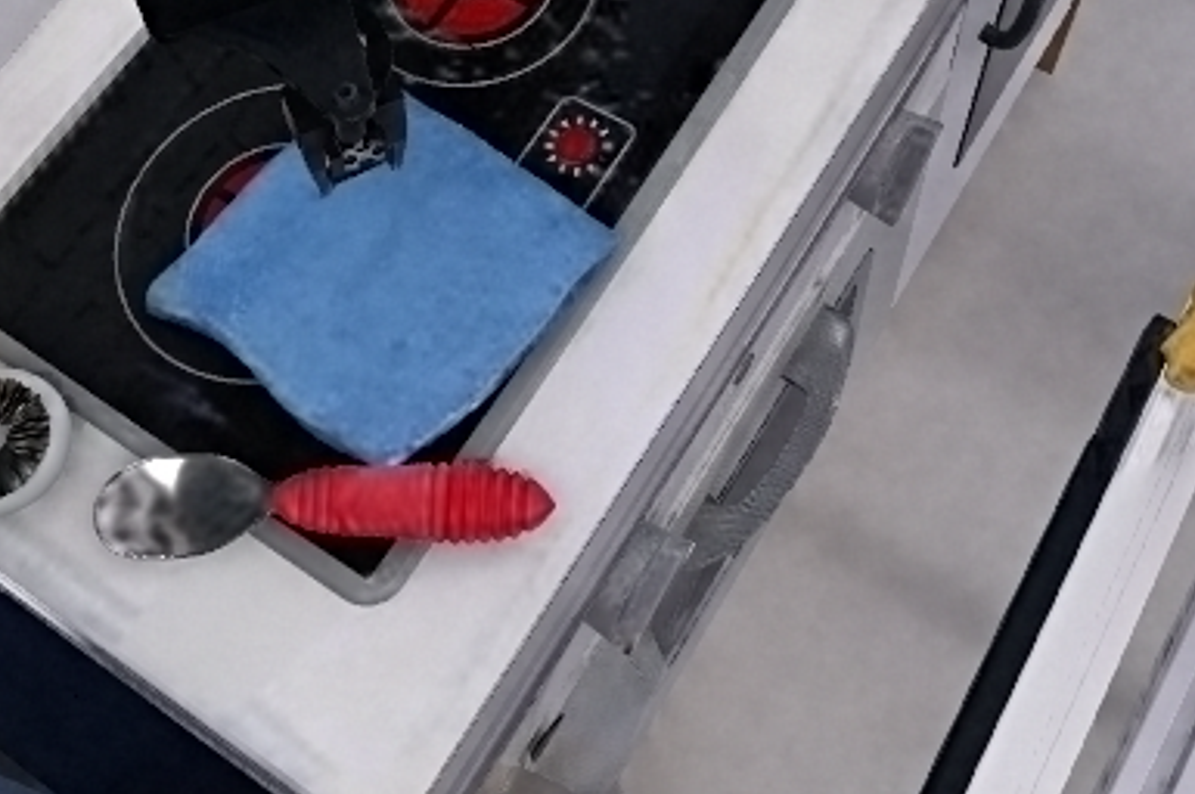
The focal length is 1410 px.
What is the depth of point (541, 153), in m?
0.470
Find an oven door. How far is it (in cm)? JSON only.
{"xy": [833, 345], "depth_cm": 59.3}
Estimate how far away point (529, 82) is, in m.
0.482
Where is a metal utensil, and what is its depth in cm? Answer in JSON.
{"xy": [175, 510], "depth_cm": 43.1}
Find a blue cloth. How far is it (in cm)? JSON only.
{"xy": [333, 336], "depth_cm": 44.2}
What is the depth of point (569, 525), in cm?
42.3
